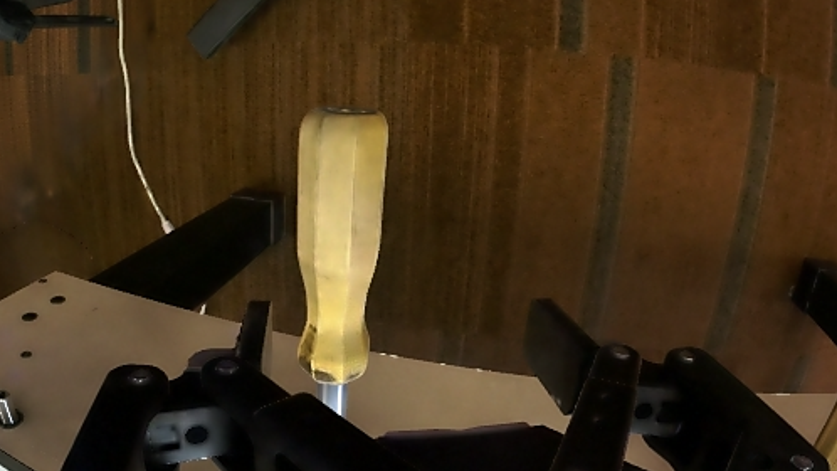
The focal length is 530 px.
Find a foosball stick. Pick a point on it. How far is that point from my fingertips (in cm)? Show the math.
Where the fingertips would meet: at (399, 312), depth ~ 16.9 cm
Foosball stick: at (330, 253), depth ~ 21.3 cm
Forward = object depth - fingertip depth = 21.3 - 16.9 = 4.4 cm
Right of the fingertips ~ -2.4 cm
Down from the fingertips ~ -1.4 cm
Distance = sqrt(forward**2 + right**2 + down**2) = sqrt(4.4**2 + (-2.4)**2 + (-1.4)**2) = 5.2 cm
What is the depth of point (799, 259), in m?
0.847
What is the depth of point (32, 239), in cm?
146.8
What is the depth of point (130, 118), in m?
1.227
